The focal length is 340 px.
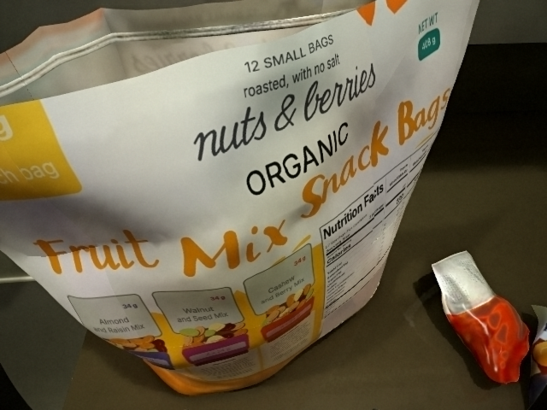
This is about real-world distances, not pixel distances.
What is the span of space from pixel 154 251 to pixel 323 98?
0.300ft

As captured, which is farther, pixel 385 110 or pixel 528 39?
pixel 528 39

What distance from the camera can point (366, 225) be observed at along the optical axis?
19.0 centimetres

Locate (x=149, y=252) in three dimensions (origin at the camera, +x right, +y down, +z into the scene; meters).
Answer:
(-0.051, 0.020, 0.141)

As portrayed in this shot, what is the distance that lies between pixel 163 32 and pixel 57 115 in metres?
0.077

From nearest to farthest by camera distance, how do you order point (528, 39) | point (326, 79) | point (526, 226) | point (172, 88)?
point (172, 88)
point (326, 79)
point (526, 226)
point (528, 39)

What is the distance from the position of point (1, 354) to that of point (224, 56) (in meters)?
0.621

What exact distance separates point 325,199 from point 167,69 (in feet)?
0.282

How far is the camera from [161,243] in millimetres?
136

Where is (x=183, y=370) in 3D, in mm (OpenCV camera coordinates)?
(-51, 93, 191)

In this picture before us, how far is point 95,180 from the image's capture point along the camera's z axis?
0.367 ft

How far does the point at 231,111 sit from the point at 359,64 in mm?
59

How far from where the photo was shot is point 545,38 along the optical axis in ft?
1.755

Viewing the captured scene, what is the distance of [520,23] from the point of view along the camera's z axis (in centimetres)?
51.5

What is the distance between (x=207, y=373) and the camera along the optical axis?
0.209m

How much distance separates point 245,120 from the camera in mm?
114

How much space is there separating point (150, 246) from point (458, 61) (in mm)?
195

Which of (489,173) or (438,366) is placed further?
(489,173)

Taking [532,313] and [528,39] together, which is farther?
[528,39]

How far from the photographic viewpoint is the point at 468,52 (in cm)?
53.5

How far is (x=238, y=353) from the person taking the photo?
19.2 cm

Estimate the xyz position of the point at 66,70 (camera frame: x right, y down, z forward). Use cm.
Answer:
(-9.1, -5.9, 14.8)

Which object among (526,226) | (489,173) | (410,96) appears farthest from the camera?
(489,173)
